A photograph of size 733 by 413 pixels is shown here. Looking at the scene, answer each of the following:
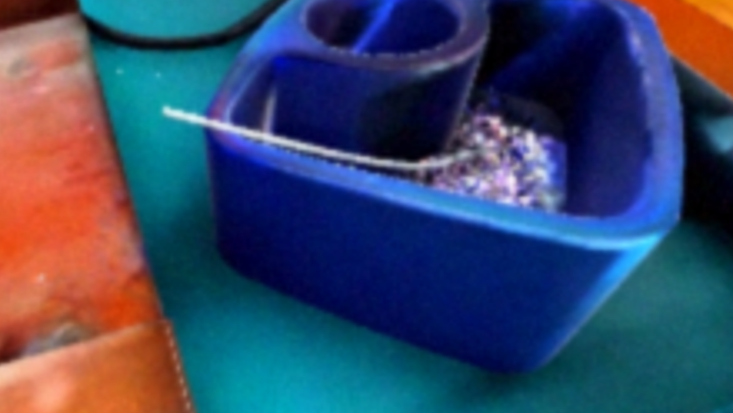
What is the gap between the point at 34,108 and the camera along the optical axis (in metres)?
0.127

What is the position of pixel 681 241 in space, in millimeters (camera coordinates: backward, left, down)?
(-155, -62, 6)

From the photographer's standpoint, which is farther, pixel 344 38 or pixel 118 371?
pixel 344 38

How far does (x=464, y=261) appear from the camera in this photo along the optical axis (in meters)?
0.100

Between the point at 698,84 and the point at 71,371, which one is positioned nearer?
the point at 71,371

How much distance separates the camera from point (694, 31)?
0.190 metres

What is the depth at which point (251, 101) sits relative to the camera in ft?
0.384

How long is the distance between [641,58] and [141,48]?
0.127m

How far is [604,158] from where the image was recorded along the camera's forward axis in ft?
0.418

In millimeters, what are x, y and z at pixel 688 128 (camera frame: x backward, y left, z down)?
(-152, -63, -18)

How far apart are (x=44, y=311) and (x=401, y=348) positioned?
70 mm

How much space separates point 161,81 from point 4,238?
0.245 feet

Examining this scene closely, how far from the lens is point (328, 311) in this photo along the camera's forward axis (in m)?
0.125

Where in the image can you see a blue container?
(418, 244)

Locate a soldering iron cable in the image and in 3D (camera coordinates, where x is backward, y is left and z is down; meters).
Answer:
(241, 24), at (-0.176, 0.040, -0.057)

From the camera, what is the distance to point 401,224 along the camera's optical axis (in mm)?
97

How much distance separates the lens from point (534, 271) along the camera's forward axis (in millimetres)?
98

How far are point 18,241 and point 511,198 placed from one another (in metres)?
0.106

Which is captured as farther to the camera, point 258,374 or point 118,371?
point 258,374
